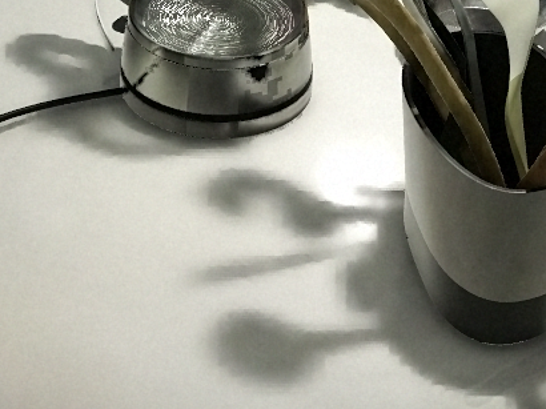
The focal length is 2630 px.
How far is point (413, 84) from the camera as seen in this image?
6.427 ft

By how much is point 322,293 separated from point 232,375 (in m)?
0.12

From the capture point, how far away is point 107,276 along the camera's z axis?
1927 mm

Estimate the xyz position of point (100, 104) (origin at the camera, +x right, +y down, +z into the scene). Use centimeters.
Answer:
(-13.9, -8.0, 211.7)

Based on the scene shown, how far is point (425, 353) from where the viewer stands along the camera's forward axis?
186.6 centimetres

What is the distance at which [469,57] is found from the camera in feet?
6.44

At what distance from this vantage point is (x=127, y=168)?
2.04 meters

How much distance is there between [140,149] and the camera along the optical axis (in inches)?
81.31

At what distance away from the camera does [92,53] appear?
2179mm

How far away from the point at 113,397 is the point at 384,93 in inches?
17.65

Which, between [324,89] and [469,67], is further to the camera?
[324,89]

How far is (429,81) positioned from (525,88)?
0.07 metres

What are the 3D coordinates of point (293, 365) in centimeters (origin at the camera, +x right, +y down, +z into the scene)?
(1.5, 11.3, 184.9)

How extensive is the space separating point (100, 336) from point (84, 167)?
0.702ft

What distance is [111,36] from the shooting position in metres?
2.20

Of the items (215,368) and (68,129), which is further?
(68,129)
